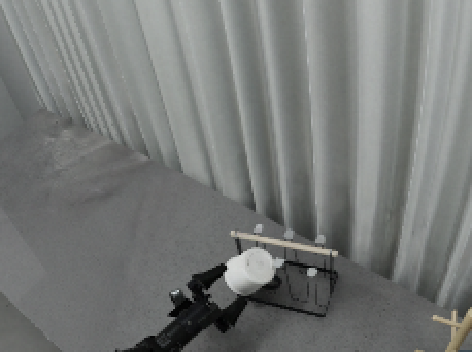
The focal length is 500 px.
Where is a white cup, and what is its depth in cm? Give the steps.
Location: (248, 272)
Edge pixels: (242, 253), (257, 289)
Span in the image = √((257 − 242)² + (289 − 253)²) = 39 px
Actual span ≈ 8.7 cm
Depth = focal length × actual span / span in the image = 500 × 8.7 / 39 = 111.5 cm
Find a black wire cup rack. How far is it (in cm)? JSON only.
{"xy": [334, 254], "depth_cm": 105.0}
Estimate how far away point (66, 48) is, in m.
1.590
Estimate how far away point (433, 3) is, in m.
0.653
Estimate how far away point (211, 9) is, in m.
1.040
